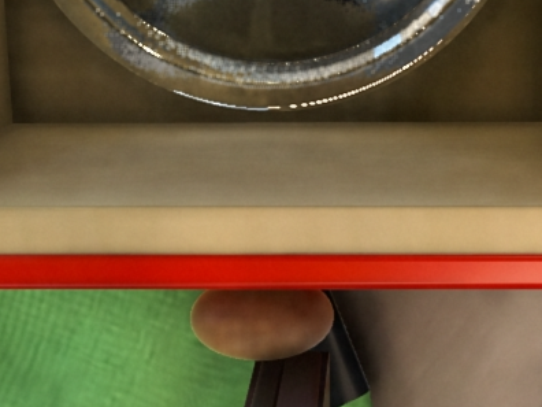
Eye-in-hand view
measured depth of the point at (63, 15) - 8.7 in
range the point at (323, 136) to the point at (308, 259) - 2.4 in
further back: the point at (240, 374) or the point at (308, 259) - the point at (240, 374)
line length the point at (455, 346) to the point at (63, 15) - 4.1 in
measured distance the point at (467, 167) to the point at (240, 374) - 3.3 in
